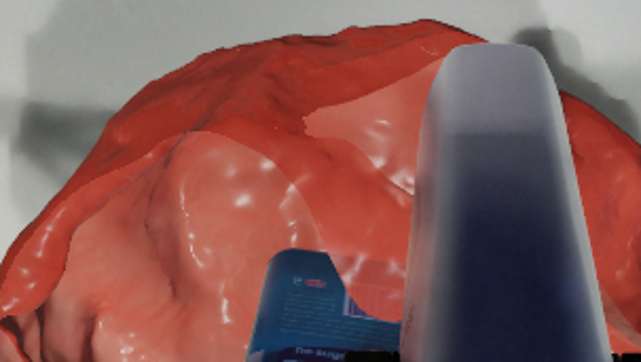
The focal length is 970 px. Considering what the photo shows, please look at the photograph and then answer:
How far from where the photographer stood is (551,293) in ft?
0.366

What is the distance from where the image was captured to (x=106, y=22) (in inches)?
12.58

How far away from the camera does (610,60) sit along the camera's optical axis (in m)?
0.307

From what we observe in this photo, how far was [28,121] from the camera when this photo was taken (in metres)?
0.341

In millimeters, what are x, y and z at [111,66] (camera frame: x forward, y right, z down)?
(327, -66, -36)

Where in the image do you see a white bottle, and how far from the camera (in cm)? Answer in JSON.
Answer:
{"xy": [525, 269], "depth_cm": 11.6}

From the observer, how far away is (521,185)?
0.134m

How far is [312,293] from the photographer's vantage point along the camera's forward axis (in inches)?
12.86

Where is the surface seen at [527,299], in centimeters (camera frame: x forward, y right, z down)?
(11.1, 2.4, 1.4)

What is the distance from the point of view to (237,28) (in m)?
0.316

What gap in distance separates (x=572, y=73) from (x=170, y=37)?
12.9 centimetres

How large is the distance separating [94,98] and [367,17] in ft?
0.310

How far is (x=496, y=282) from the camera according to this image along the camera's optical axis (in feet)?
0.374

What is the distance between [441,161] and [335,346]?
16.8 centimetres
